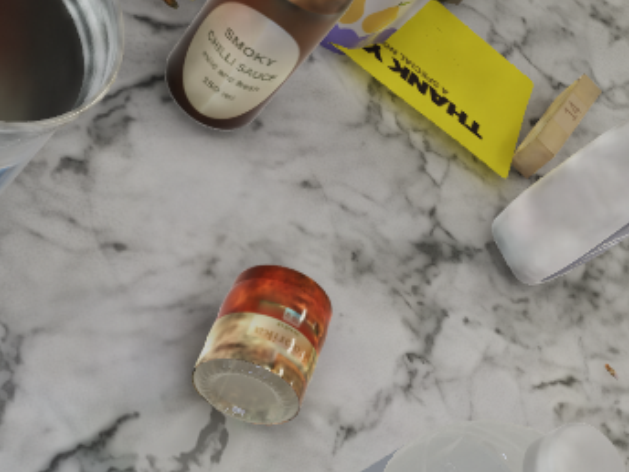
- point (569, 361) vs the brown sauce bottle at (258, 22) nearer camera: The brown sauce bottle at (258, 22).
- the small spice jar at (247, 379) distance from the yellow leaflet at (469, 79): 27 cm.
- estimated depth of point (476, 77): 68 cm.
